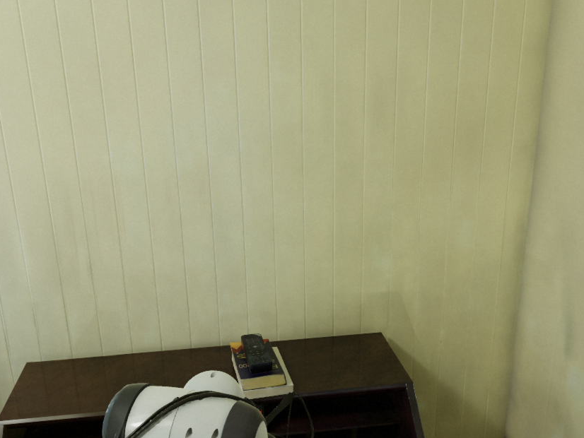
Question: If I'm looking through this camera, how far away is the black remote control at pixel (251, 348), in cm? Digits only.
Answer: 148

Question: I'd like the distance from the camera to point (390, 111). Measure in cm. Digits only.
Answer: 157

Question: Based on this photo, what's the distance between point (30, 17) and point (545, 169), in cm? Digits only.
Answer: 137

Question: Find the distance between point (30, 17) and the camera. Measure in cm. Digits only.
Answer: 136

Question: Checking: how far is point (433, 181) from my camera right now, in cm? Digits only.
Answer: 164

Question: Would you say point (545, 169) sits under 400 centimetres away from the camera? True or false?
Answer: True

